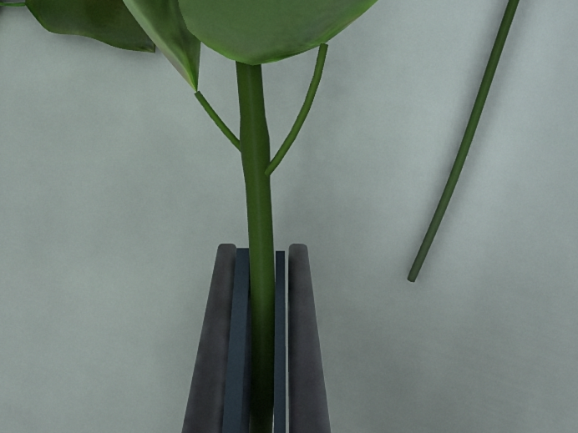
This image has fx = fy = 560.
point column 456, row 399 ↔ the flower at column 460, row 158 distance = 116 mm
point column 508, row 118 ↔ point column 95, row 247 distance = 217 mm
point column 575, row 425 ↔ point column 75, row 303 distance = 261 mm
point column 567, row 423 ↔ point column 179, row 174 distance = 220 mm
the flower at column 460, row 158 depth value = 244 mm
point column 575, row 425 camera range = 260 mm
